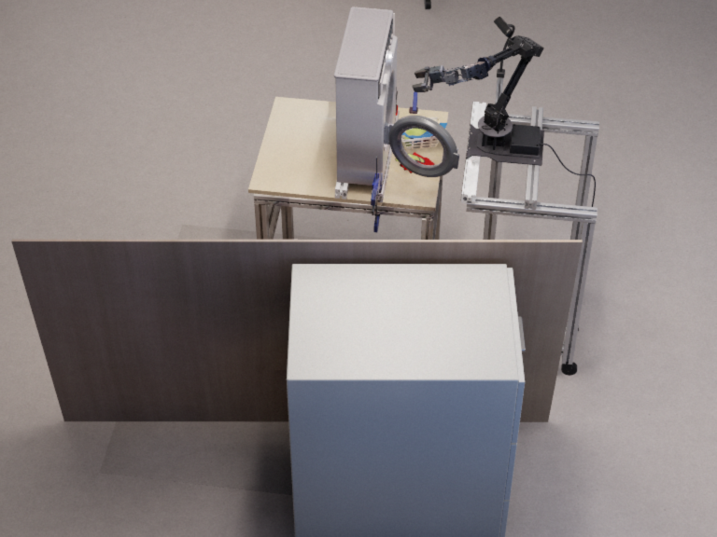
Find the distance between the grey laundry machine door at (412, 139) and the camera.
A) 263 centimeters
B) 445 centimeters
B
Which is further into the scene, the surface at (696, 475) or the surface at (317, 293)?
A) the surface at (696, 475)
B) the surface at (317, 293)
A
Checking: how far is the surface at (514, 157) from my camera right now?
A) 2029 centimeters
B) 459 centimeters
C) 965 centimeters
B
Identify whichever of the surface at (590, 394) and the surface at (434, 270) lies farther from the camera.
A) the surface at (590, 394)
B) the surface at (434, 270)
A
Does the camera see the surface at (691, 524) from a shorter distance than the surface at (612, 274)?
A) No
B) Yes
B
Not the pixel distance, the real one: how far is the grey laundry machine door at (412, 139) from the surface at (317, 293)?
A) 143 centimeters
B) 67 centimeters
C) 307 centimeters
D) 659 centimeters
B
